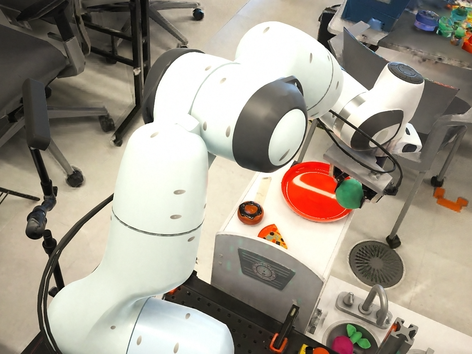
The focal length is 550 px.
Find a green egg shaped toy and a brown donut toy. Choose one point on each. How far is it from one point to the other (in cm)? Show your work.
Green egg shaped toy: at (353, 187), depth ~ 118.8 cm
Brown donut toy: at (250, 210), depth ~ 123.9 cm
Offset in the image plane ~ 22.8 cm
Depth offset = 123.9 - 118.8 = 5.1 cm
Distance = sqrt(offset in the image plane**2 + depth offset**2) = sqrt(22.8**2 + 5.1**2) = 23.4 cm
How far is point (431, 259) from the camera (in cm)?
224.2
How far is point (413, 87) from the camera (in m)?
0.95
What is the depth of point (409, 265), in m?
2.21
